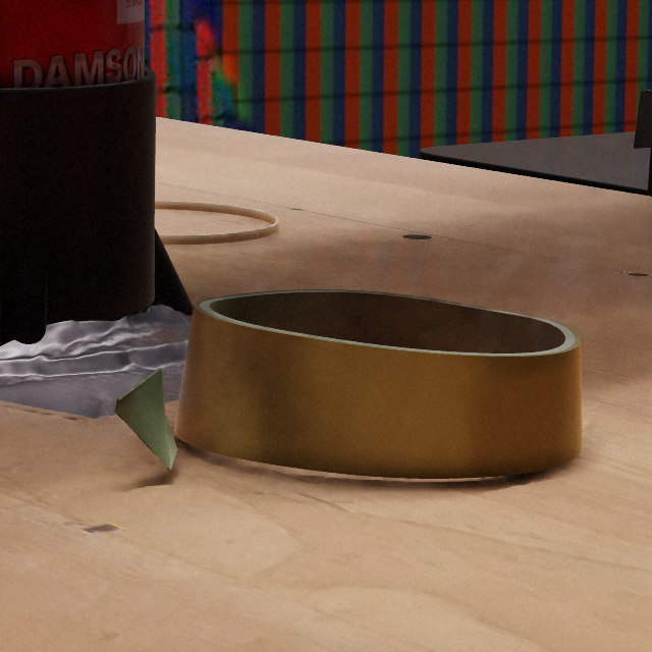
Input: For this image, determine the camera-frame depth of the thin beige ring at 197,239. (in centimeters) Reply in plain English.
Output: The thin beige ring at 197,239 sits 77.8 centimetres from the camera.
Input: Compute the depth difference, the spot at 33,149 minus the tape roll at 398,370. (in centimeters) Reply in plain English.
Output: Taking the tape roll at 398,370 as the reference, the spot at 33,149 is farther away by 9.6 centimetres.
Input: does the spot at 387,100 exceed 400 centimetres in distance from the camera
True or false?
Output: False.
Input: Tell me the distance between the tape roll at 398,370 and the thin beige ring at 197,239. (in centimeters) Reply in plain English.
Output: The estimated distance from the thin beige ring at 197,239 to the tape roll at 398,370 is 30.3 centimetres.
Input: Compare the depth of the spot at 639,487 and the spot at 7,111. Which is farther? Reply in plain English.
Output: Out of the spot at 639,487 and the spot at 7,111, the one further from the camera is the spot at 7,111.
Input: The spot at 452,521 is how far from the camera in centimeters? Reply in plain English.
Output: The distance between the camera and the spot at 452,521 comes out to 46.3 centimetres.
